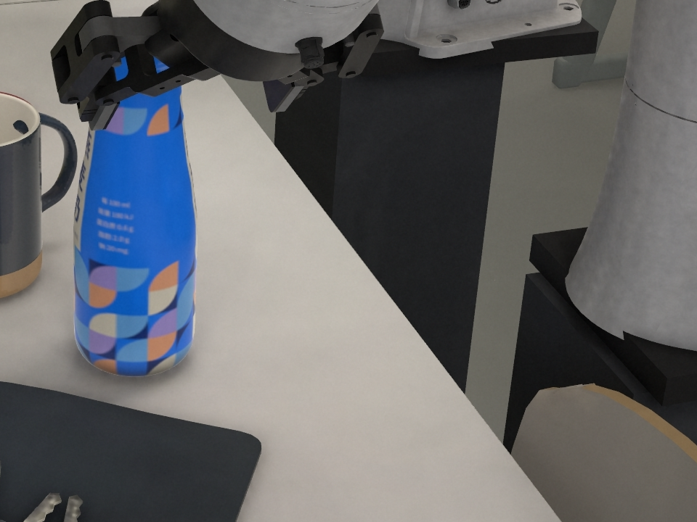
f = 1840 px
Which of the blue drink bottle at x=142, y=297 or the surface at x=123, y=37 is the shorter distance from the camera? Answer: the surface at x=123, y=37
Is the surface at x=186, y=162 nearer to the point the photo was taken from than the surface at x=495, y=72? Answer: yes
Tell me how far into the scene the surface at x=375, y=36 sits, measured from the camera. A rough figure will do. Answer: 33 inches
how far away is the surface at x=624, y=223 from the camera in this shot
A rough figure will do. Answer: 42 inches
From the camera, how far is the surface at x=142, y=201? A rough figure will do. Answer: 38 inches
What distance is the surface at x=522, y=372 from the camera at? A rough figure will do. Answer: 47 inches
